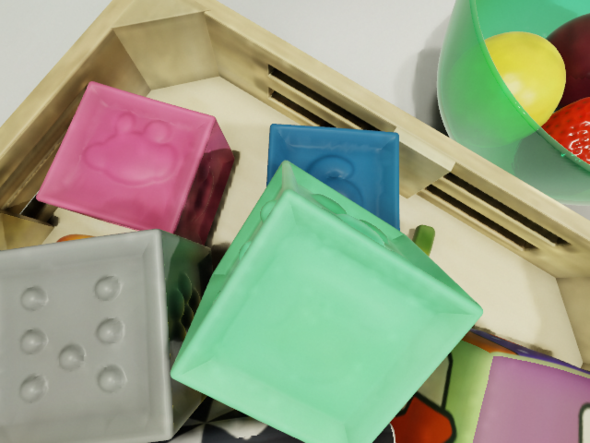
Checking: how far is the pink block at (127, 151) from my camera right now?
Answer: ~13.5 cm
Next: depth of the spot at pixel (399, 436) minus depth of the spot at pixel (150, 424).
Answer: ~4.0 cm
How much farther off is the spot at pixel (442, 205) than the green block at (338, 282)?
Answer: ~10.9 cm
Depth comparison between the spot at pixel (269, 162) and the spot at pixel (112, 419): which is farther?
Answer: The spot at pixel (269, 162)
What is the depth value of the spot at pixel (487, 401)?
Answer: ~9.8 cm
In this picture, how far from the camera is the spot at pixel (351, 341)?
Answer: ~8.2 cm
